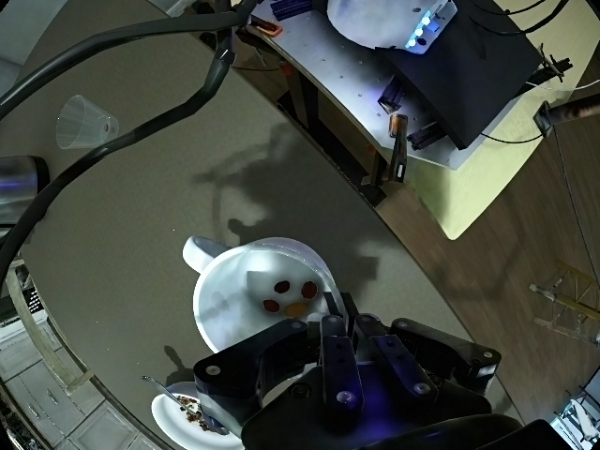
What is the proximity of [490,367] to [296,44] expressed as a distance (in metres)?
0.425

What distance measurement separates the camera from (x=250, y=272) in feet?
0.666

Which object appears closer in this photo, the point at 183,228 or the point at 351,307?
the point at 351,307

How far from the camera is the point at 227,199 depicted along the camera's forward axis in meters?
0.296

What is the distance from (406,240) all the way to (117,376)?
1.242 metres

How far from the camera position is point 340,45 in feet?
1.033

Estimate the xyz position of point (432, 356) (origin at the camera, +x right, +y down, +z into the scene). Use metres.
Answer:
(0.061, 0.061, 0.094)

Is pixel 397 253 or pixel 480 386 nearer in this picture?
pixel 480 386

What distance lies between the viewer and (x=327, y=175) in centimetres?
28.5

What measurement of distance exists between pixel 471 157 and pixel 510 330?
1.638 metres

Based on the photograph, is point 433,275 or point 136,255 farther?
point 433,275

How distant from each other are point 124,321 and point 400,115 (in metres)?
0.535

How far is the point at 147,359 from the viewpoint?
0.336 metres

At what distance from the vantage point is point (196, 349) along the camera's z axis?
0.323 metres

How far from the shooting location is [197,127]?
0.290 metres

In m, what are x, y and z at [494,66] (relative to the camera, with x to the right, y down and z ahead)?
(0.302, -0.247, 0.255)

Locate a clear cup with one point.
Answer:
(75,127)

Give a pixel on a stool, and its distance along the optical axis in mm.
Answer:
[551, 295], 936 mm

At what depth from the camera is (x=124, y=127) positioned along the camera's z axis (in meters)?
0.297
